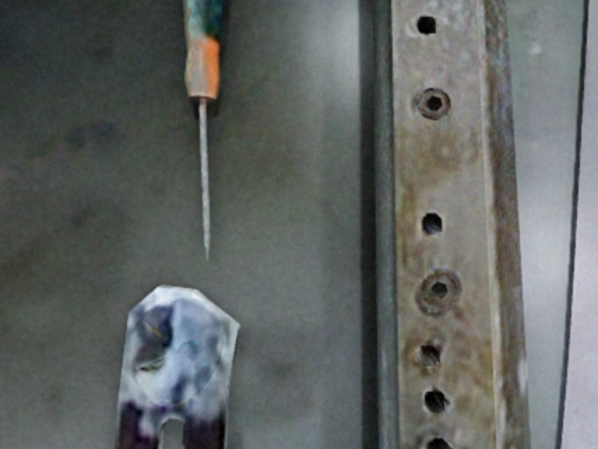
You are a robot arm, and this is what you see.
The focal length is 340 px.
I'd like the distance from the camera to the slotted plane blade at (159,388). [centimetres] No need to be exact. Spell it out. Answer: fifteen centimetres
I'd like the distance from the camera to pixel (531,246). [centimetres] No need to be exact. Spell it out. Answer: fourteen centimetres
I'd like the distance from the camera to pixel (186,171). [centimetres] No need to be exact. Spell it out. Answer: fifteen centimetres
